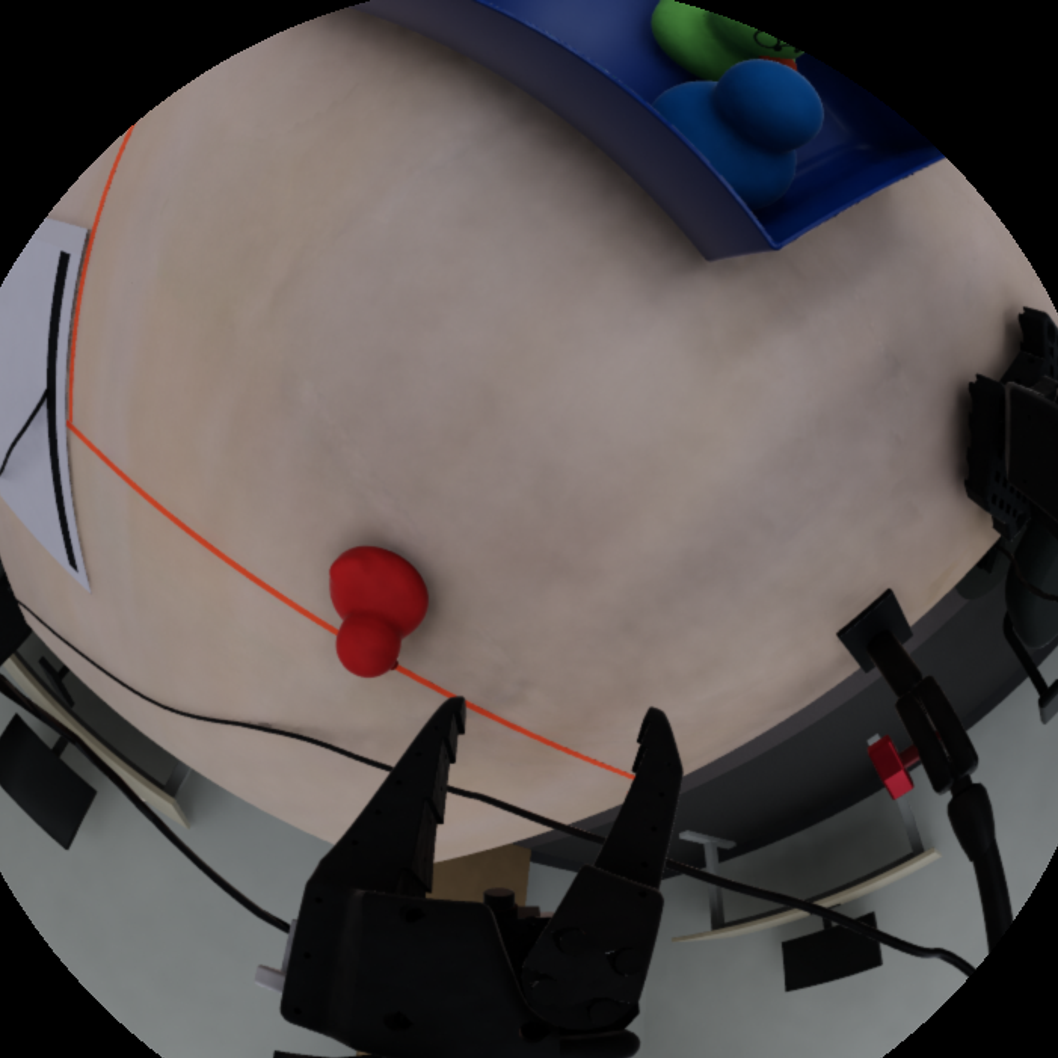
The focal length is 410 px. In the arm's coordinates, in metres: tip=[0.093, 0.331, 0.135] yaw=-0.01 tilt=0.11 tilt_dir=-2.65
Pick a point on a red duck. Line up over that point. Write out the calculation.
Red duck: at (376, 593)
Where the gripper would land: (526, 587)
Offset right in the picture ≈ -0.058 m
Offset up in the picture ≈ 0.007 m
Picture right, in the arm's axes = (cos(yaw), sin(yaw)) = (cos(-0.01), sin(-0.01)) = (1.000, -0.010)
Picture up, in the arm's axes = (-sin(yaw), cos(yaw)) = (0.010, 1.000)
Move = offset right × picture right + offset up × picture up = -0.058 × (1.000, -0.010) + 0.007 × (0.010, 1.000) = (-0.058, 0.008) m
New position = tip + move = (0.093, 0.331) + (-0.058, 0.008) = (0.035, 0.339) m
Distance to move = √((-0.058)² + 0.008²) = 0.059 m
Lined up before moving (within 0.02 m)? 0.059 ≥ 0.02, so no
